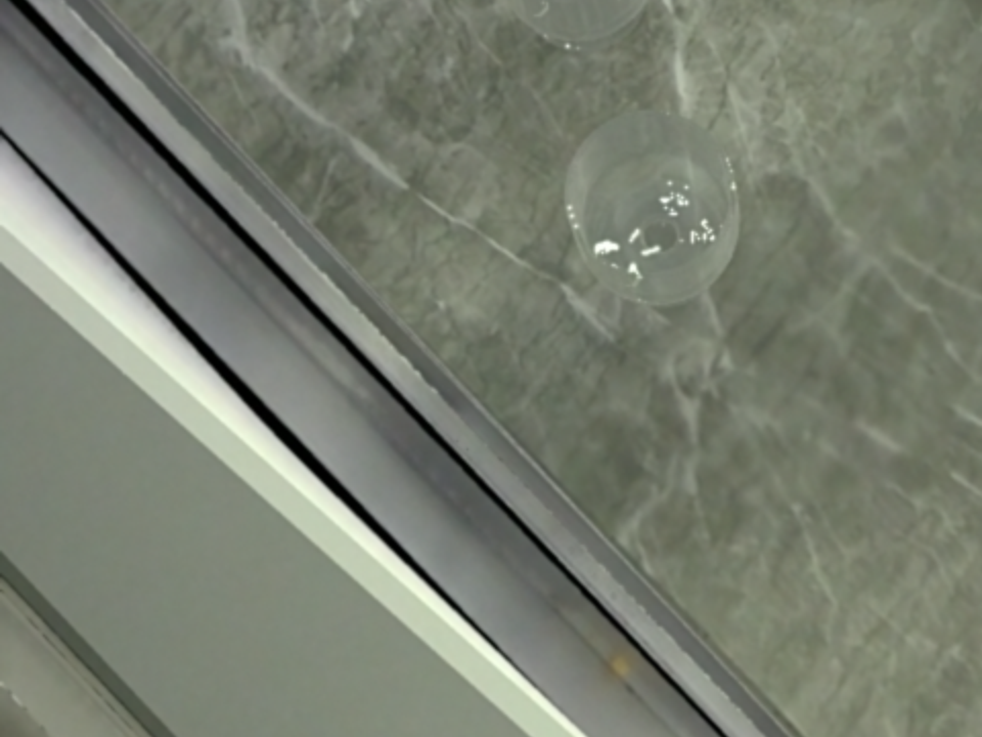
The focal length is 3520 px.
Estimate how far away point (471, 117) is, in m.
1.506
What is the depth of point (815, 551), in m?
1.477
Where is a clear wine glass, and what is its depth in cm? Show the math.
Position in the image: (647, 193)
Edges: (567, 208), (738, 208)
Apparent span = 738 - 567 = 171 px
True span ≈ 6.7 cm
Depth = focal length * true span / apparent span = 3520 * 6.7 / 171 = 137.9 cm
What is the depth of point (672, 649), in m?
1.484
